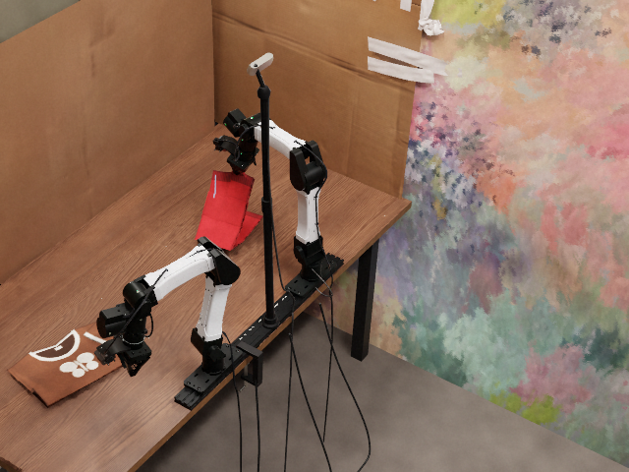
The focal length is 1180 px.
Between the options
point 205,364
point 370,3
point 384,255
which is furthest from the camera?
point 384,255

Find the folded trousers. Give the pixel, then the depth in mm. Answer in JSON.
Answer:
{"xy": [224, 190], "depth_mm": 3853}

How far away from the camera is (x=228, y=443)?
164.79 inches

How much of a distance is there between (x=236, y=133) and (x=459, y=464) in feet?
4.72

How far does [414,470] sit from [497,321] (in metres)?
0.60

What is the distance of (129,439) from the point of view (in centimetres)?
321.0

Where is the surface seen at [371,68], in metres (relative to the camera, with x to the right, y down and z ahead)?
(0.185, -0.549, 3.864)

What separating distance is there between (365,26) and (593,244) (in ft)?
3.31

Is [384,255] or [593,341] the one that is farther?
[384,255]

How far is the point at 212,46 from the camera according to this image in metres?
4.16

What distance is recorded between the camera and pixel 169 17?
3.88 meters

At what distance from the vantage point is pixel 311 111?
13.523ft

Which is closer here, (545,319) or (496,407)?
(545,319)

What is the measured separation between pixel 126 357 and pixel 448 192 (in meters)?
1.37

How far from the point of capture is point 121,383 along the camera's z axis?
3367 mm

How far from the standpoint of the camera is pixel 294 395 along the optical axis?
4.38m

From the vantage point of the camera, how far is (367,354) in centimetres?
455.3

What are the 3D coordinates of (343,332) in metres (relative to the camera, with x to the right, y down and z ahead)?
(0.114, 0.382, 4.651)
